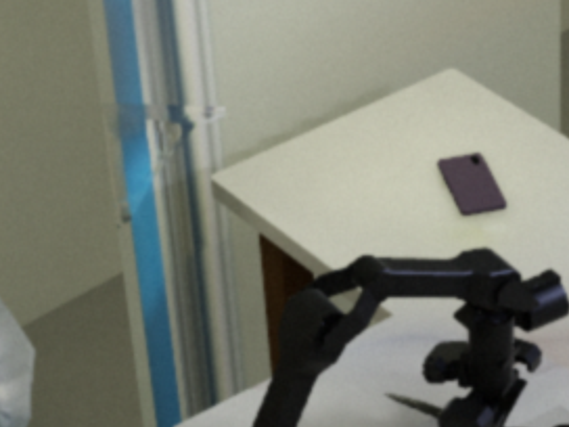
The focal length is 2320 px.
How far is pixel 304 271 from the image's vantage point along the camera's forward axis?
3.646 m

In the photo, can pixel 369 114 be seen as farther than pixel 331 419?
Yes

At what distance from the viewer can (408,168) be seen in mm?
3567

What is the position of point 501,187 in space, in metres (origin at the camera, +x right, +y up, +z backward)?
(0.329, 0.040, -3.508)

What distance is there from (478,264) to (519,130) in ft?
2.830

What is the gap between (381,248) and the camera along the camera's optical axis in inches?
133.86

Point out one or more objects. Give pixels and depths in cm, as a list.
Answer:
- phone (469, 191): 348.9 cm

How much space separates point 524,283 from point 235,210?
0.777 m

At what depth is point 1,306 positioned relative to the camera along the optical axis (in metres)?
4.317

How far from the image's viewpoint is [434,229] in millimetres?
3430

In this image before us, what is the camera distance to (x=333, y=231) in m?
3.443

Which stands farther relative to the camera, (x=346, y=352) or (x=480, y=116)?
(x=480, y=116)

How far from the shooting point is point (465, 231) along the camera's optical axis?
11.222ft

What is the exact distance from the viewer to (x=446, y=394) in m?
3.114

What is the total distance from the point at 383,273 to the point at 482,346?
0.226 m

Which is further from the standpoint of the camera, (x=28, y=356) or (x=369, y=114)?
(x=28, y=356)

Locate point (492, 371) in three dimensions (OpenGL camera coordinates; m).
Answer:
(0.259, -0.197, -2.882)

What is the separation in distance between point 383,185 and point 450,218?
13.8 cm
